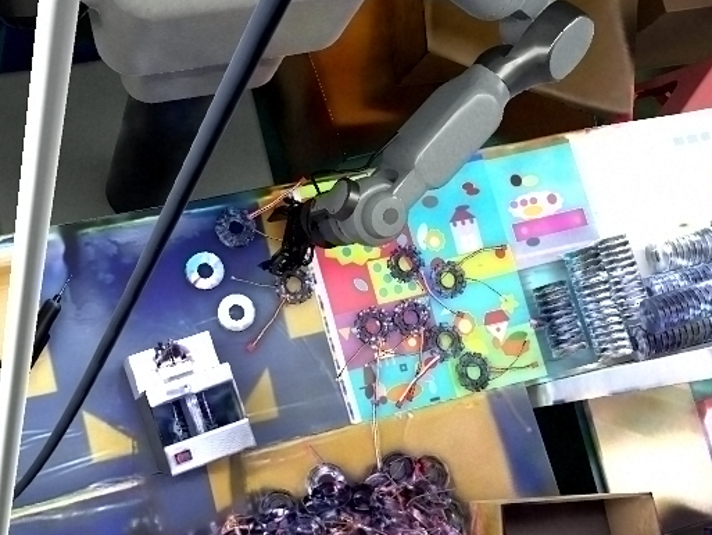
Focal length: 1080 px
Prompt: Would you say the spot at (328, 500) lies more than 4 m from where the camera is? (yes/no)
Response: no

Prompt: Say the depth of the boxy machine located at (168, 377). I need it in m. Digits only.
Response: 1.54

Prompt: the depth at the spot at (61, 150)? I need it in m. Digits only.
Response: 2.12

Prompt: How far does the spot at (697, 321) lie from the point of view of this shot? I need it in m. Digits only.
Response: 1.86

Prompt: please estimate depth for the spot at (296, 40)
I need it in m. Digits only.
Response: 1.25

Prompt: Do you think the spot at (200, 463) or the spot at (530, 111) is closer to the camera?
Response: spot at (200, 463)

